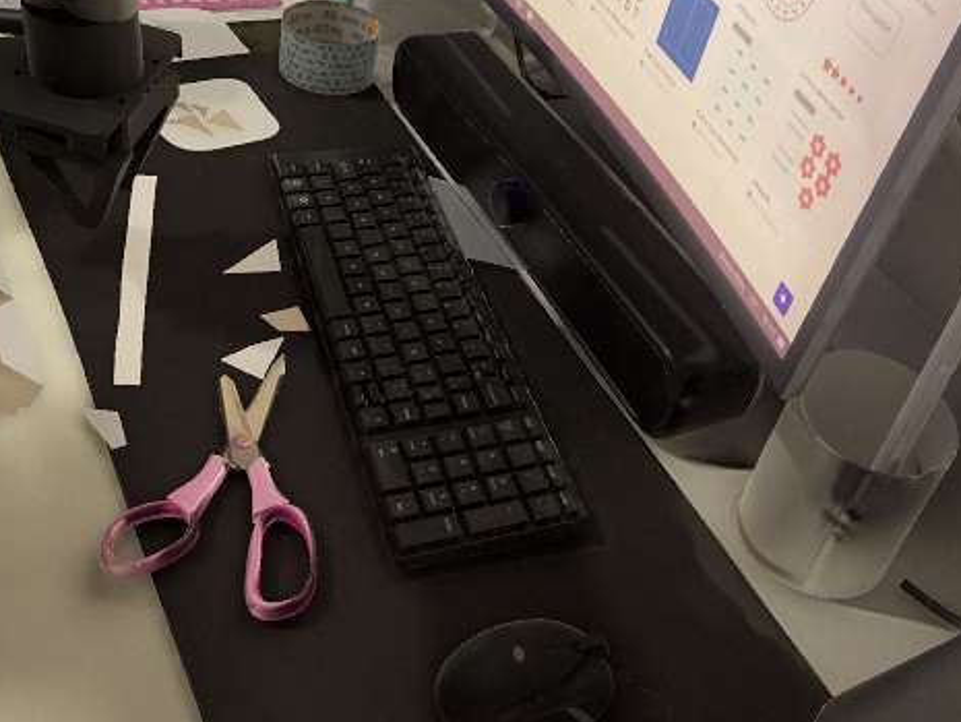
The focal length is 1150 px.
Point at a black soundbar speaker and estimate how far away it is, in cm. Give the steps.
Location: (583, 236)
Endpoints: (522, 265), (626, 187)
Span in pixels = √((626 - 522)² + (265 - 187)²) = 130 px
True span ≈ 8.8 cm
Distance = focal length · true span / span in pixels = 1150 · 8.8 / 130 = 77.8 cm
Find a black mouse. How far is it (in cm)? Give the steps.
Location: (528, 671)
Endpoints: (436, 696), (611, 673)
Span in pixels = √((611 - 436)² + (696 - 673)²) = 177 px
True span ≈ 8.2 cm
Distance = focal length · true span / span in pixels = 1150 · 8.2 / 177 = 53.3 cm
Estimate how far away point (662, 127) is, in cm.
64.4
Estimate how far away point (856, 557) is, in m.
0.599
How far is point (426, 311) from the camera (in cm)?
70.6
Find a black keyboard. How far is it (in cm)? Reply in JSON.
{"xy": [453, 476], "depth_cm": 60.8}
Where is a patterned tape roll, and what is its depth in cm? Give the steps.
Location: (348, 54)
Endpoints: (281, 44), (377, 50)
Span in pixels = √((377 - 281)² + (50 - 44)²) = 96 px
True span ≈ 7.4 cm
Distance = focal length · true span / span in pixels = 1150 · 7.4 / 96 = 88.6 cm
